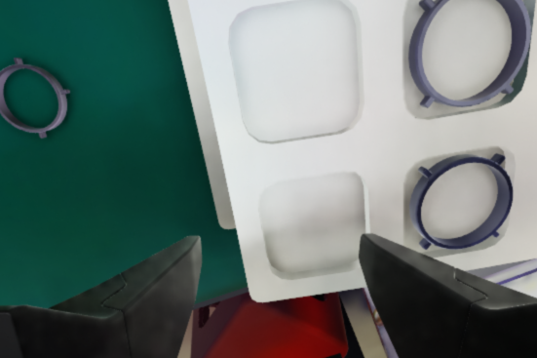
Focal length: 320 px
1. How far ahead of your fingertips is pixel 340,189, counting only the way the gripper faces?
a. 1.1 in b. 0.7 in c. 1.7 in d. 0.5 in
c
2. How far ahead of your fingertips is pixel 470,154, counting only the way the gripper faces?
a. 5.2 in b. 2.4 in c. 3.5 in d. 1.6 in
d
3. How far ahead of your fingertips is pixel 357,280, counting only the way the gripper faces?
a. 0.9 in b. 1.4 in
b
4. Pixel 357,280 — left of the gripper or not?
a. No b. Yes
a
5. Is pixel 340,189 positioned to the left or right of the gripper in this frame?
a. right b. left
a
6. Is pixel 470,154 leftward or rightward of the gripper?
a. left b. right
b
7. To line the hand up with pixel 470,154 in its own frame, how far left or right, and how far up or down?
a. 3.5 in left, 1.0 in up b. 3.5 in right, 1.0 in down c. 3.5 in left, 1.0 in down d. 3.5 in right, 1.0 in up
d
